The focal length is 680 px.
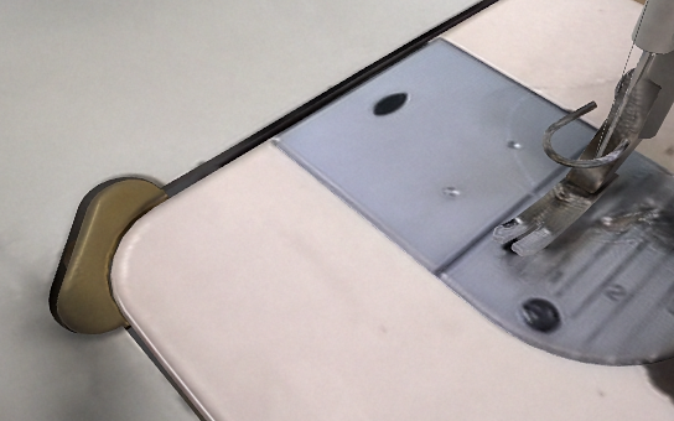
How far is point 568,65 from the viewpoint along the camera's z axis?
7.42 inches

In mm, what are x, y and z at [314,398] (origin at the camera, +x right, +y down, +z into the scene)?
(-4, 34, 124)

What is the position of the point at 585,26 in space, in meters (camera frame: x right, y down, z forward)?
(0.072, -0.054, 0.200)

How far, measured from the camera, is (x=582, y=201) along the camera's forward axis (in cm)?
14.6

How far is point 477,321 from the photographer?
5.33 inches

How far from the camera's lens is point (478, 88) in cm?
18.0

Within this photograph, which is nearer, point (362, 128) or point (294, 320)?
point (294, 320)

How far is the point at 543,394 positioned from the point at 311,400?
0.138ft

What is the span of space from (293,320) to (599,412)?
58 millimetres

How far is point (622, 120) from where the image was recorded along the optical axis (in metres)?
0.14

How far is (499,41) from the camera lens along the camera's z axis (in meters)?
0.19

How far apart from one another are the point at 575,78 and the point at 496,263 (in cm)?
6.9

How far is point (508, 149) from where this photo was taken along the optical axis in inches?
6.54

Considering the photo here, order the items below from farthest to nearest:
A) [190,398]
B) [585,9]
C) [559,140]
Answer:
1. [585,9]
2. [559,140]
3. [190,398]

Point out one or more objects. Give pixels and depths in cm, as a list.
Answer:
- sewing machine slide plate (423, 149): 16.5 cm

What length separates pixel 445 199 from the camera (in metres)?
0.15

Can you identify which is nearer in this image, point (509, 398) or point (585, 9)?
point (509, 398)

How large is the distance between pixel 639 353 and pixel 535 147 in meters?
0.06
